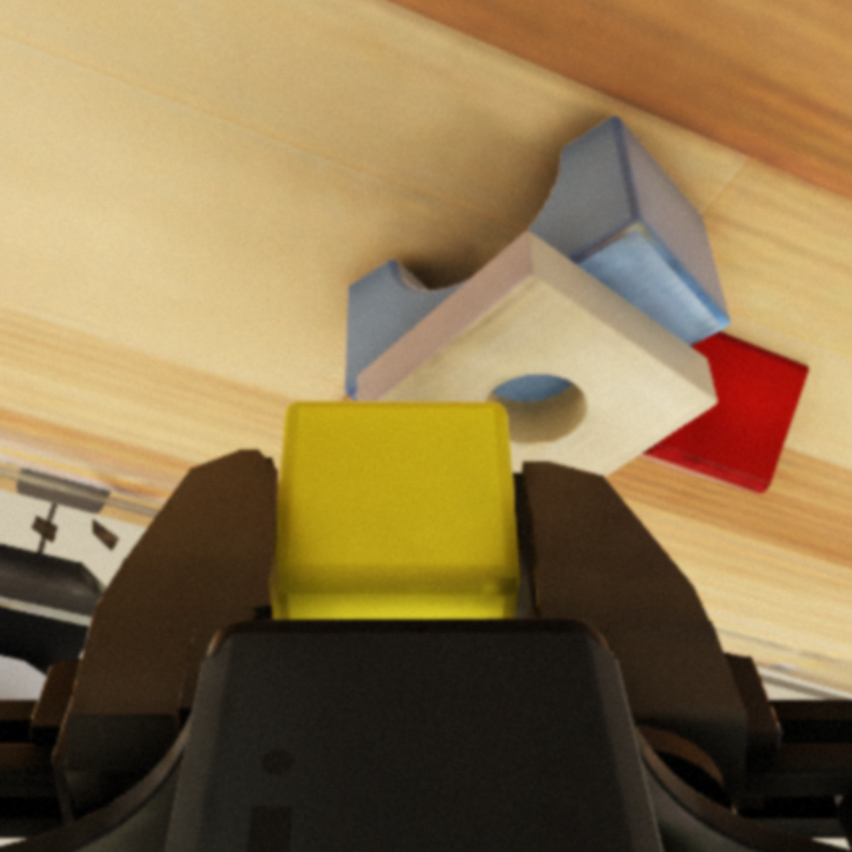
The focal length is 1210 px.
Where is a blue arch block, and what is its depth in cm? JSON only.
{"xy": [647, 243], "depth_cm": 18.6}
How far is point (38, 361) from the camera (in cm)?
24.8
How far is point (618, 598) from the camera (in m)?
0.12
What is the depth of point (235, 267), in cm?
22.8
